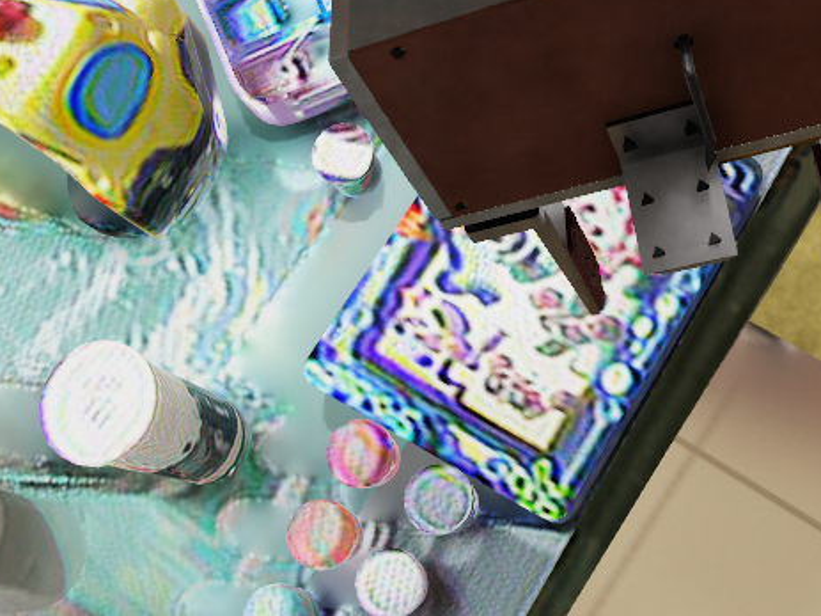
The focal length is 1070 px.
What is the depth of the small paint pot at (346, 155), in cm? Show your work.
Physical size ≈ 4.1 cm
Edge pixels: (321, 133), (375, 187)
Size in pixels = √((375 - 321)² + (187 - 133)²) = 76 px
Distance from the camera = focal length × physical size / size in pixels = 1070 × 4.1 / 76 = 57.7 cm
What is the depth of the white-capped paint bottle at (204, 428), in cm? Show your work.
Physical size ≈ 4.4 cm
Edge pixels: (186, 481), (216, 396)
Size in pixels = √((216 - 186)² + (481 - 396)²) = 90 px
Distance from the camera = focal length × physical size / size in pixels = 1070 × 4.4 / 90 = 52.3 cm
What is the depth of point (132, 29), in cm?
56.9
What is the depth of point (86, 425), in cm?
45.2
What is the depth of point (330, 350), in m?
0.524
